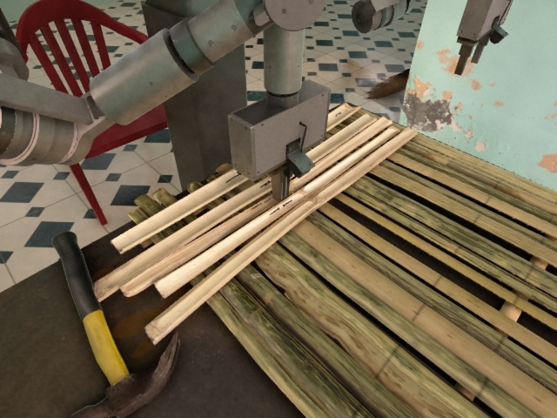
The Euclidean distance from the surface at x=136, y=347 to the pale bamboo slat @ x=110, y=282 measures 9.7 centimeters.
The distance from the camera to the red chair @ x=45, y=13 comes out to 124.7 centimeters.
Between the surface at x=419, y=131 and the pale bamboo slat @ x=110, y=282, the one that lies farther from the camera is the surface at x=419, y=131.
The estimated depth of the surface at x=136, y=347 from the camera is 46.0 centimeters.
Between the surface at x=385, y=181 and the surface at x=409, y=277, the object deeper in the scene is the surface at x=385, y=181.
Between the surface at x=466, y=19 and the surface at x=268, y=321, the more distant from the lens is the surface at x=466, y=19.
